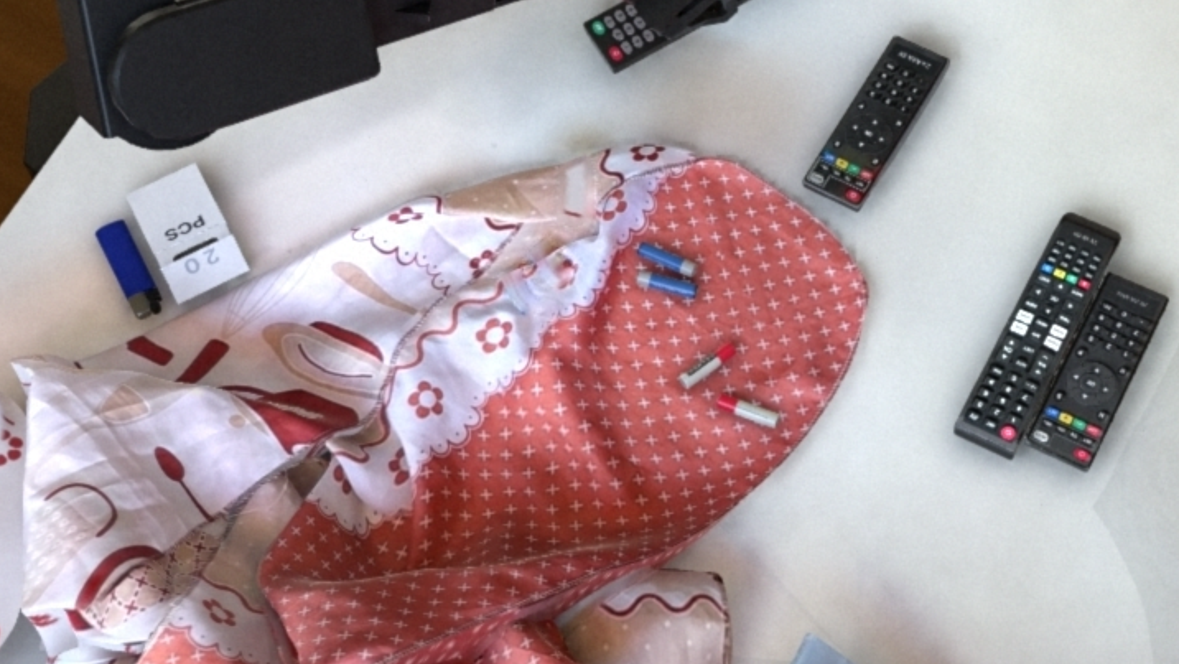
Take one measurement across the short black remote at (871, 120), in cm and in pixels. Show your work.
Physical size ≈ 4.8 cm
Endpoints: (849, 106), (905, 141)
Size in pixels = sqrt((905 - 849)^2 + (141 - 106)^2) = 66 px
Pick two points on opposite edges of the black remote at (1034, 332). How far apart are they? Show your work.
Physical size ≈ 4.4 cm
Endpoints: (1007, 319), (1066, 348)
Size in pixels = sqrt((1066 - 1007)^2 + (348 - 319)^2) = 66 px
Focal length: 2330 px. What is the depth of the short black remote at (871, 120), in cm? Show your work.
Depth = focal length * physical size / size in pixels = 2330 * 4.8 / 66 = 169.5 cm
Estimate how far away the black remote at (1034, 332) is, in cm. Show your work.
Depth = focal length * physical size / size in pixels = 2330 * 4.4 / 66 = 155.3 cm
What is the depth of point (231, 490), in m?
1.510
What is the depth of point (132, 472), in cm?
146.8
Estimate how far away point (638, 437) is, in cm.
157.7
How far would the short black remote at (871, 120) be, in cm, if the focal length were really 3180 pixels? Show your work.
Depth = focal length * physical size / size in pixels = 3180 * 4.8 / 66 = 231.3 cm
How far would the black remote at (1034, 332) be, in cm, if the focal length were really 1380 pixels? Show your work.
Depth = focal length * physical size / size in pixels = 1380 * 4.4 / 66 = 92.0 cm
